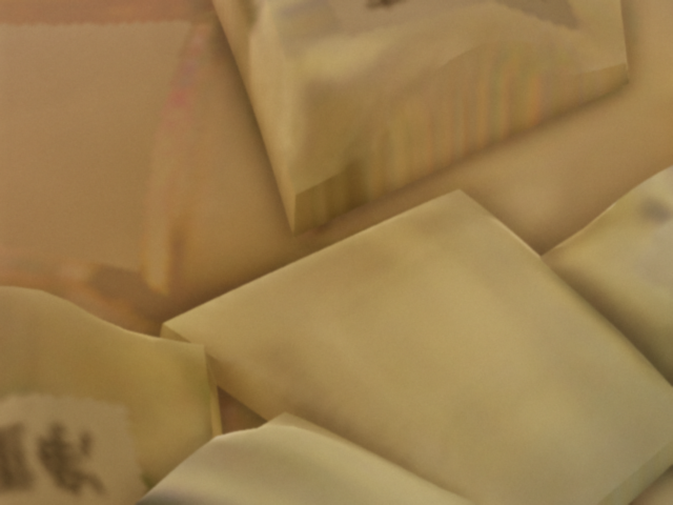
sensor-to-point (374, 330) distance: 37.1 centimetres.
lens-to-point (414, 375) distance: 36.4 centimetres.
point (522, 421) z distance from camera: 36.0 centimetres.
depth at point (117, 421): 35.7 centimetres.
